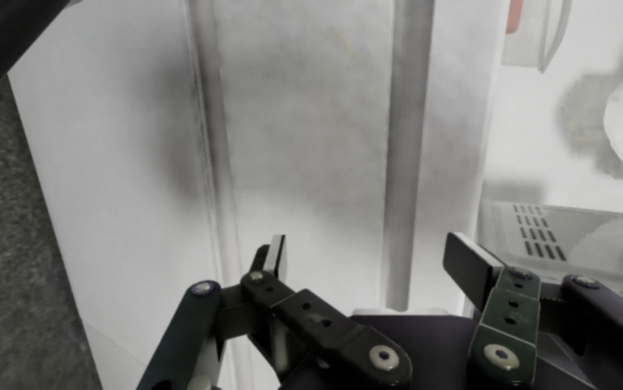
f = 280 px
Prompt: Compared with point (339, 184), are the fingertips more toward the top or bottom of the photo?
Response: The fingertips are nearer the bottom of the photo than point (339, 184).

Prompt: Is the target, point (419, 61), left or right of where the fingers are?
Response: Easy: right.

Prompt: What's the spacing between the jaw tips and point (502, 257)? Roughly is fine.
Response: Around 27 cm to point (502, 257).

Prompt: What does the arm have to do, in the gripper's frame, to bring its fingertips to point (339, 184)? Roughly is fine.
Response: 1 cm to the left, 2 cm up and 7 cm forward to reach point (339, 184).

